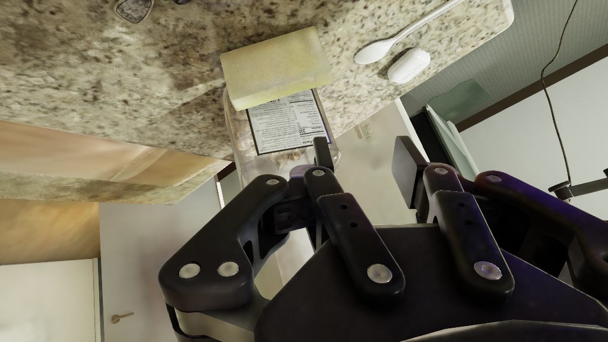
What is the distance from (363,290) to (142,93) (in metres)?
0.40

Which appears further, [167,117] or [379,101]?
[379,101]

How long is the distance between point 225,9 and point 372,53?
0.20m

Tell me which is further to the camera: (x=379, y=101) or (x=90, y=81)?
(x=379, y=101)

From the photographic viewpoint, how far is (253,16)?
337mm

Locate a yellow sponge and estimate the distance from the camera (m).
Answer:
(290,66), 0.353 m

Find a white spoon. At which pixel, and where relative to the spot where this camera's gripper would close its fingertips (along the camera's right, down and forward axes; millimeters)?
(385, 45), offset (78, -155, 249)

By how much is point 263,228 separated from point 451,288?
7.2 cm

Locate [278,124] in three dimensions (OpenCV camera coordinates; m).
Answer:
(-0.031, -0.056, 0.388)

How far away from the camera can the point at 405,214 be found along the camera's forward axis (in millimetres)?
1737

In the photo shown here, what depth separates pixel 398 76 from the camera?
1.560 ft

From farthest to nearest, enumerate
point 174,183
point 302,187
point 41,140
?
1. point 174,183
2. point 41,140
3. point 302,187

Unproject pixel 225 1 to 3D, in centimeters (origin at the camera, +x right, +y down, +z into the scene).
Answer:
(-7.6, -16.4, 31.2)

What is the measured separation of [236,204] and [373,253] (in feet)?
0.16

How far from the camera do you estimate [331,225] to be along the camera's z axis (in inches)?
3.64

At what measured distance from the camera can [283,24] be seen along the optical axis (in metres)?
0.36

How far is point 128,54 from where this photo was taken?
1.101ft

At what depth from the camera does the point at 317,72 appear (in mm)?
346

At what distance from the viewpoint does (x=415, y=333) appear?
0.07 metres
